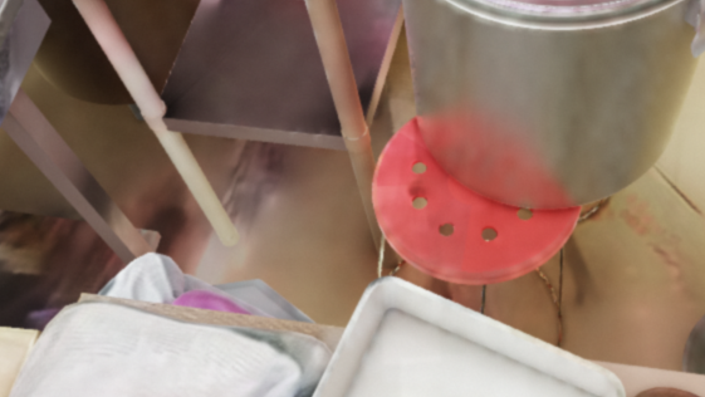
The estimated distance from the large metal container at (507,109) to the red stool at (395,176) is 0.29 m.
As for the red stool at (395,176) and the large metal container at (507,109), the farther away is the red stool.
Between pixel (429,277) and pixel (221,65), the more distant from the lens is pixel (429,277).
